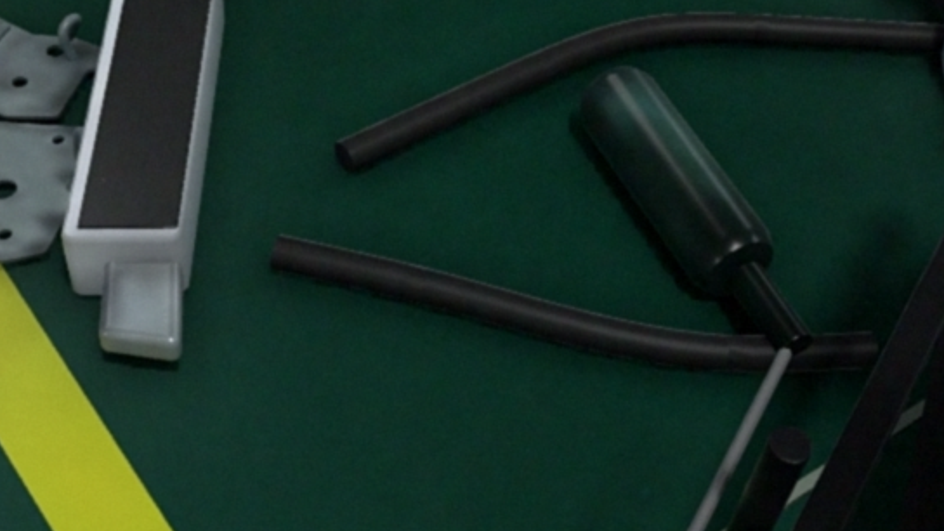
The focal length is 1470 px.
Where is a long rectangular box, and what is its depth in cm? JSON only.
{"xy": [155, 200], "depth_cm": 35.5}
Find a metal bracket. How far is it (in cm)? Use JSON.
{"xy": [13, 51], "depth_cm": 40.7}
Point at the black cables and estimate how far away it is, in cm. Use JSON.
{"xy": [367, 264], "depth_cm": 36.8}
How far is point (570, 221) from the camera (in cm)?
39.8
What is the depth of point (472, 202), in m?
0.398
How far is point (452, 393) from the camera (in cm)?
35.7
